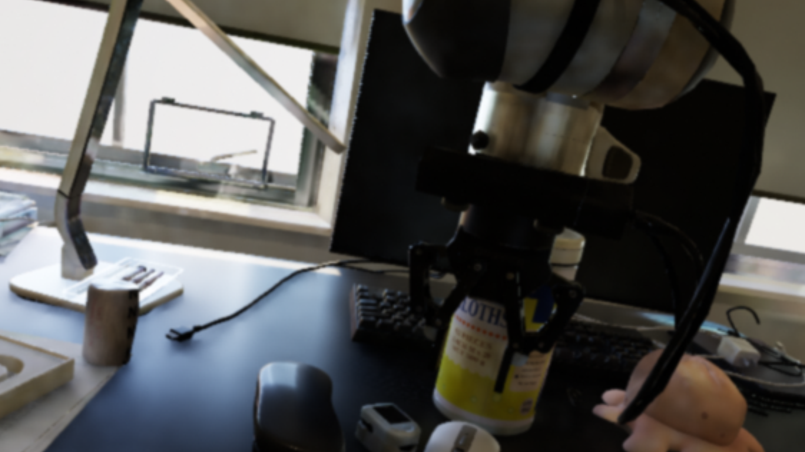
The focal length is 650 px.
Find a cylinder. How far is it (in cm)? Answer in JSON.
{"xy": [119, 299], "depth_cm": 63.1}
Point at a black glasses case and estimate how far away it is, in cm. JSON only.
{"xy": [304, 412], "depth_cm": 53.4}
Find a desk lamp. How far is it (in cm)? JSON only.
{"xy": [42, 286], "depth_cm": 80.0}
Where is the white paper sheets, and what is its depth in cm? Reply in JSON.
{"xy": [9, 446], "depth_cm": 49.2}
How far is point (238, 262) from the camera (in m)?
1.10
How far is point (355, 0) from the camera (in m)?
1.20
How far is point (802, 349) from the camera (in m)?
1.45
